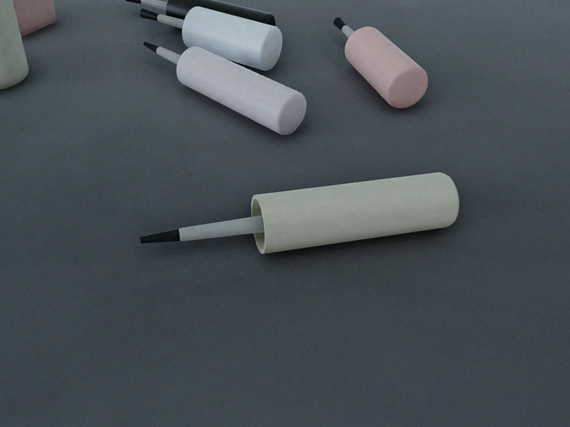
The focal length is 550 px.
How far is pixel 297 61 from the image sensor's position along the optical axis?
246 millimetres

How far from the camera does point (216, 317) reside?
0.429 ft

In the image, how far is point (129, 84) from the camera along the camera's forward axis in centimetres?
22.0

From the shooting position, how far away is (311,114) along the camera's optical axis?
0.21m

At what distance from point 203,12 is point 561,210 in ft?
0.53

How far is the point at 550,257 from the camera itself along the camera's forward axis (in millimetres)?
156

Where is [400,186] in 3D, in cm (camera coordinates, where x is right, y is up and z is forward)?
(3.1, 0.7, 14.9)

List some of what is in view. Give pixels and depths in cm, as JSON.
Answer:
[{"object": "cream brush cap", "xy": [322, 223], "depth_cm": 14.2}, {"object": "white brush cap", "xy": [213, 27], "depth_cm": 23.1}, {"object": "pale pink brush cap", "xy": [288, 110], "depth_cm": 18.9}]

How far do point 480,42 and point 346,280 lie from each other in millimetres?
185

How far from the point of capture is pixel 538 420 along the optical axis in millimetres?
117

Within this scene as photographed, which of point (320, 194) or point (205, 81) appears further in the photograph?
point (205, 81)

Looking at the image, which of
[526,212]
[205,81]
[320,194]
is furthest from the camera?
[205,81]

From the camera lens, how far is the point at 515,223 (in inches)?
6.55

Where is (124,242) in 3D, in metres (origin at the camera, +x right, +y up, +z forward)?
(-0.044, -0.008, 0.148)

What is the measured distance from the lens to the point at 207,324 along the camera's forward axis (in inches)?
5.07

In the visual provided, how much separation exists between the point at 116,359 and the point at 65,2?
23.8cm

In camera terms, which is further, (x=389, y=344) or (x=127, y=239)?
(x=127, y=239)

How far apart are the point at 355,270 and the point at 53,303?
0.252ft
